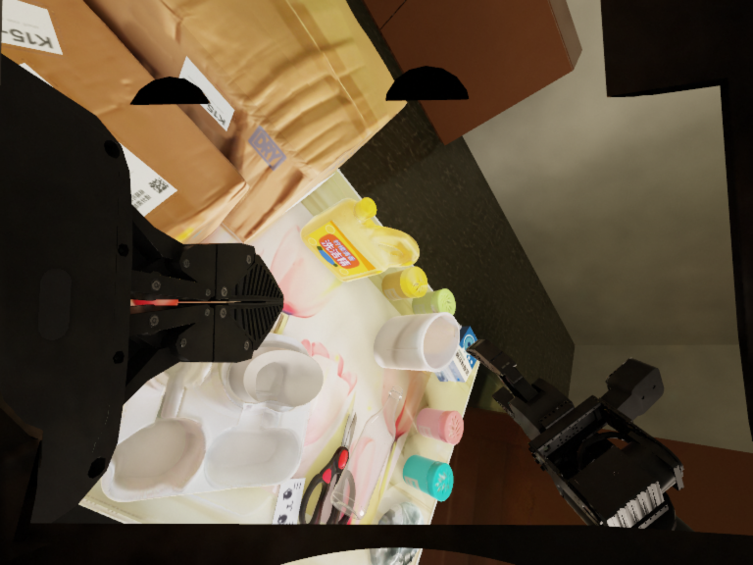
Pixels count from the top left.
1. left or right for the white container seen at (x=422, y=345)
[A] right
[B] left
[A] right
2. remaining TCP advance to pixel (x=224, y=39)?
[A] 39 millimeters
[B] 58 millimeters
[B] 58 millimeters
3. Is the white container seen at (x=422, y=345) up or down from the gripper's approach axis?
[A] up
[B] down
[B] down
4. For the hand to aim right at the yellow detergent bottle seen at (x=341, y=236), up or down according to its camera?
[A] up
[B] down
[A] up
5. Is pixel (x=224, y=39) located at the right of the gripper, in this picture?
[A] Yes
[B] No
[B] No
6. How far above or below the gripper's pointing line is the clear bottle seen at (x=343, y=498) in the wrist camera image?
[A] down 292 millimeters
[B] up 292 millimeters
[A] down 292 millimeters
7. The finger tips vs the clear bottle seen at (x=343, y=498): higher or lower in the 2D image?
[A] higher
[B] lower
[A] higher
